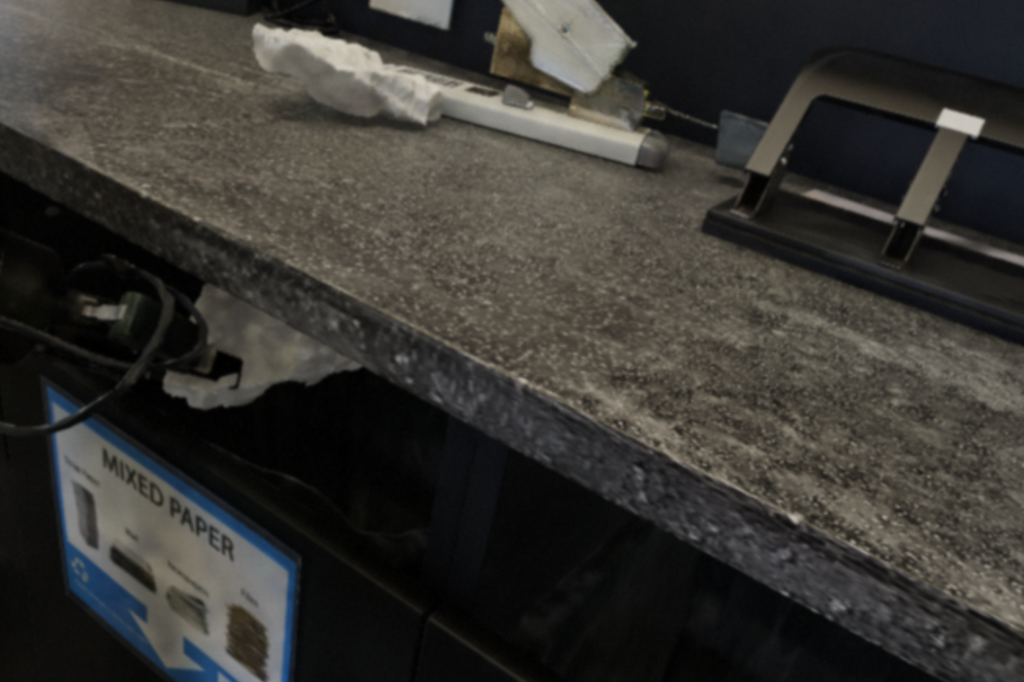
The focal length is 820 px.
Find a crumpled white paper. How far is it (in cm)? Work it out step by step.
Location: (366, 76)
Endpoints: (254, 46), (440, 108)
Apparent span = sqrt((440 - 254)^2 + (108 - 46)^2) = 196 px
Actual span ≈ 16.7 cm
Depth = focal length * actual span / apparent span = 820 * 16.7 / 196 = 69.9 cm
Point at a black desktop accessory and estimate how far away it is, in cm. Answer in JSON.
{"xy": [907, 97], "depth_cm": 57.8}
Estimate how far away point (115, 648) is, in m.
0.736
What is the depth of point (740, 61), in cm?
86.1
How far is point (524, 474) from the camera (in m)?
0.454
